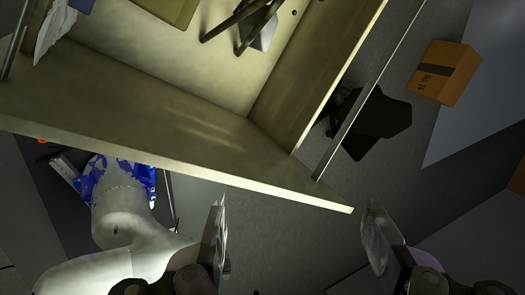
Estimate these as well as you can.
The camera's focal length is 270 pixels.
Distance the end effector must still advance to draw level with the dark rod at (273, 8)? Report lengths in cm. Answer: 19.3 centimetres
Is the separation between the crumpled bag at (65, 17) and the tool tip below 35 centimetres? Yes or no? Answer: Yes
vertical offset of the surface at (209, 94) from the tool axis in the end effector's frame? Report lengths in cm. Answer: Down 2.3 centimetres
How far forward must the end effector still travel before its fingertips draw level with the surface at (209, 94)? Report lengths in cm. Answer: 33.8 centimetres
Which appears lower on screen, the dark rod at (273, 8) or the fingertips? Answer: The fingertips
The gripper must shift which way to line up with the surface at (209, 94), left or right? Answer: Left
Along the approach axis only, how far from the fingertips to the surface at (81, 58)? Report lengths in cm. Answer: 17.6 centimetres
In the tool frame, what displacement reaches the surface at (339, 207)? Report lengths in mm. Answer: Right 72 millimetres, down 98 millimetres, forward 121 millimetres
